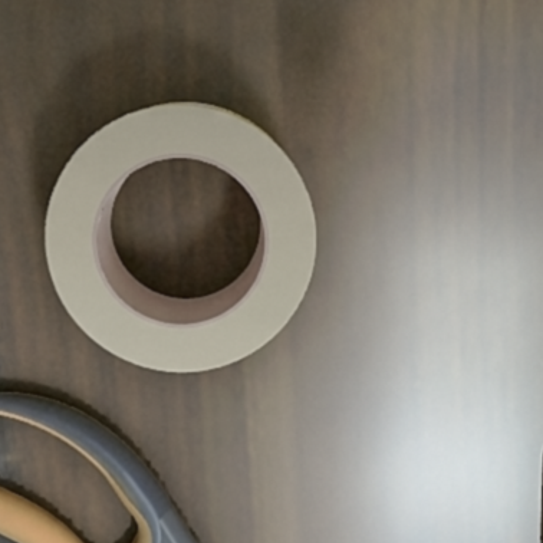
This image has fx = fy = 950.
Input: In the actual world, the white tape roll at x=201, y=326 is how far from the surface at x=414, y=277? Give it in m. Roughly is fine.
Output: 0.06
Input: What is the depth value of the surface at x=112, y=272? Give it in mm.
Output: 230
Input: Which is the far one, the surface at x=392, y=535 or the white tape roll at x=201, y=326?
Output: surface at x=392, y=535
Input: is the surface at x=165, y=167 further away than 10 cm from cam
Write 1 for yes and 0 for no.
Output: 1
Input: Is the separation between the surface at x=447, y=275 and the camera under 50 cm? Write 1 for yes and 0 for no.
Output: 1
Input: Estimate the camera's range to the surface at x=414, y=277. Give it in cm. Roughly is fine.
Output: 25
